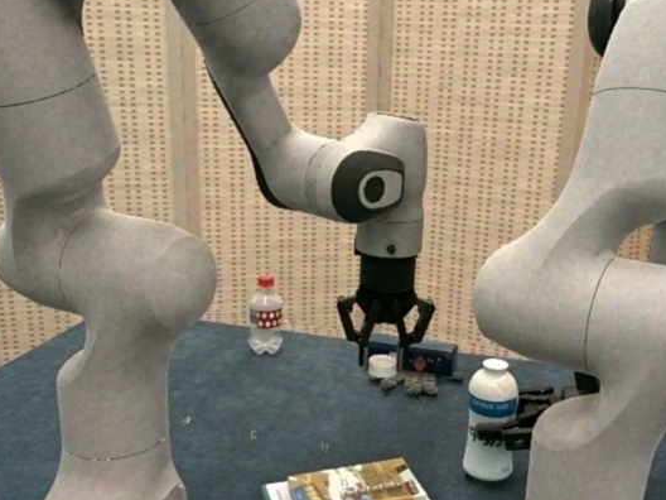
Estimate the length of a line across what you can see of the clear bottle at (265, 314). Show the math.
Physical size ≈ 11.6 cm
Edge pixels: (265, 288), (265, 349)
Apparent size = 349 - 288 = 61 px
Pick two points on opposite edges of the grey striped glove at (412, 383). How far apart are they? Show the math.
Physical size ≈ 12.4 cm
Edge pixels: (368, 377), (437, 387)
Apparent size = √((437 - 368)² + (387 - 377)²) = 70 px
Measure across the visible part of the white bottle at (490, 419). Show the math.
Physical size ≈ 16.7 cm
Edge pixels: (487, 480), (495, 358)
Apparent size = √((495 - 487)² + (480 - 358)²) = 122 px
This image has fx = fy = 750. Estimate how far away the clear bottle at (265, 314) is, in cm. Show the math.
Distance = focal length · physical size / apparent size = 750 · 11.6 / 61 = 142.6 cm
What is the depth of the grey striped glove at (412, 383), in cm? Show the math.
Distance = focal length · physical size / apparent size = 750 · 12.4 / 70 = 132.9 cm
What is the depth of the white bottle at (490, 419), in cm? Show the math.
Distance = focal length · physical size / apparent size = 750 · 16.7 / 122 = 102.7 cm
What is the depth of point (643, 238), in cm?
200.8
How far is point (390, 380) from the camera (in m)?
1.306
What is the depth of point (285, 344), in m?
1.479
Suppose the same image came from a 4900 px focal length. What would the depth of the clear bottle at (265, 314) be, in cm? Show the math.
Distance = focal length · physical size / apparent size = 4900 · 11.6 / 61 = 931.8 cm
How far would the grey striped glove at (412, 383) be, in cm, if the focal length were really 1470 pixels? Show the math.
Distance = focal length · physical size / apparent size = 1470 · 12.4 / 70 = 260.4 cm
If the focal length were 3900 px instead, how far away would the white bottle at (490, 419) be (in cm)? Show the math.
Distance = focal length · physical size / apparent size = 3900 · 16.7 / 122 = 533.9 cm
